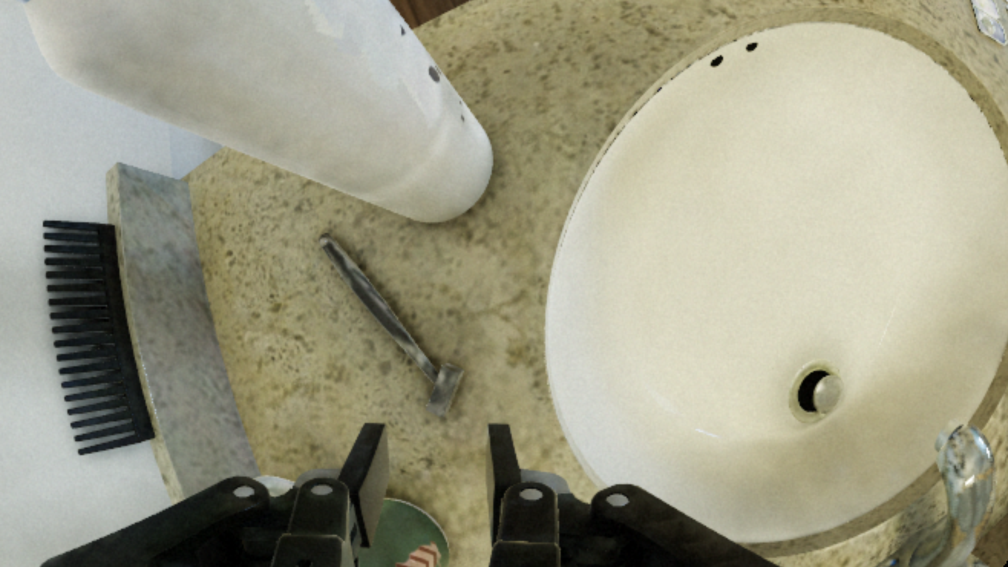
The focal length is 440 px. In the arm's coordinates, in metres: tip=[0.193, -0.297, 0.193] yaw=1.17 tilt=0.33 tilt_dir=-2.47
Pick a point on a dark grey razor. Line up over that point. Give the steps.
Dark grey razor: pixel (440, 400)
Where the gripper would land: (505, 381)
Error right in the picture ≈ -0.034 m
Error up in the picture ≈ -0.011 m
Picture right, in the arm's axes = (cos(yaw), sin(yaw)) = (cos(1.17), sin(1.17)) = (0.390, 0.921)
Picture up, in the arm's axes = (-sin(yaw), cos(yaw)) = (-0.921, 0.390)
Move = error right · picture right + error up · picture up = -0.034 · (0.390, 0.921) + (-0.011) · (-0.921, 0.390) = (-0.003, -0.036) m
Goal = tip + move = (0.193, -0.297) + (-0.003, -0.036) = (0.190, -0.333) m
Distance to move = √((-0.003)² + (-0.036)²) = 0.036 m
Lined up before the move (within 0.02 m)? 0.036 ≥ 0.02, so no
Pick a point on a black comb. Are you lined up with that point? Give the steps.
Black comb: pixel (109, 296)
Where the gripper would land: (505, 381)
Error right in the picture ≈ -0.246 m
Error up in the picture ≈ 0.037 m
Picture right, in the arm's axes = (cos(yaw), sin(yaw)) = (cos(1.17), sin(1.17)) = (0.390, 0.921)
Picture up, in the arm's axes = (-sin(yaw), cos(yaw)) = (-0.921, 0.390)
Move = error right · picture right + error up · picture up = -0.246 · (0.390, 0.921) + 0.037 · (-0.921, 0.390) = (-0.130, -0.212) m
Goal = tip + move = (0.193, -0.297) + (-0.130, -0.212) = (0.063, -0.509) m
Distance to move = √((-0.130)² + (-0.212)²) = 0.249 m
Lined up (within 0.02 m)? 0.249 ≥ 0.02, so no
